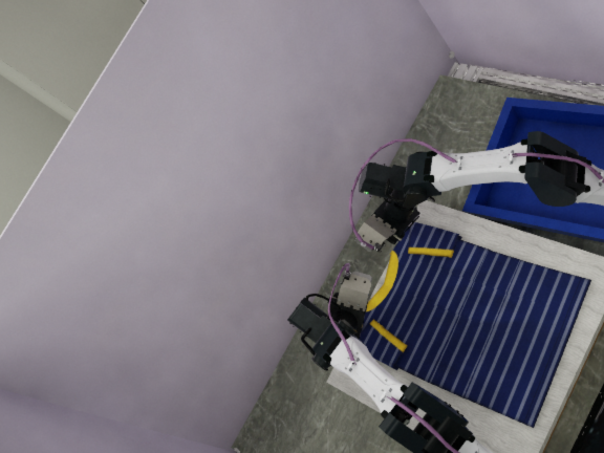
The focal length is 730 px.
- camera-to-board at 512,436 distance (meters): 1.4
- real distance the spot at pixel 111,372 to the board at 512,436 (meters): 0.8
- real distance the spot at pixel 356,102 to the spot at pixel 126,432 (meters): 0.9
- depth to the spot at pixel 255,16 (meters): 1.4
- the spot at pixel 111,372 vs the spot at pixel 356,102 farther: spot at pixel 356,102
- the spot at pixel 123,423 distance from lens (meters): 1.5
